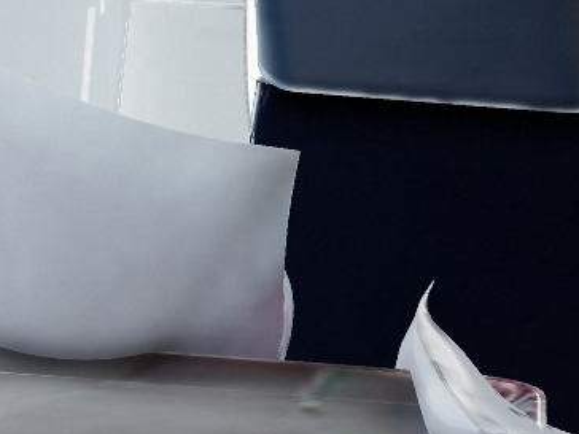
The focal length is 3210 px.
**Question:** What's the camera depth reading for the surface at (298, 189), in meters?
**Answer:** About 0.965 metres.

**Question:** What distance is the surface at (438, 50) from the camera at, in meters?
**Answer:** About 0.928 metres.

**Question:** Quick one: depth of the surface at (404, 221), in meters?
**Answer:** About 0.960 metres.

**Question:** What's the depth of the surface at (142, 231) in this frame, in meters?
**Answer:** About 0.782 metres.

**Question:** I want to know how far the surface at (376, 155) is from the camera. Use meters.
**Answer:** About 0.958 metres.

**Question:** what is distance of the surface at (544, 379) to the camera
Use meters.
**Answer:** About 0.965 metres.

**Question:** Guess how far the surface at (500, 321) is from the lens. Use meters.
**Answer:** About 0.961 metres.

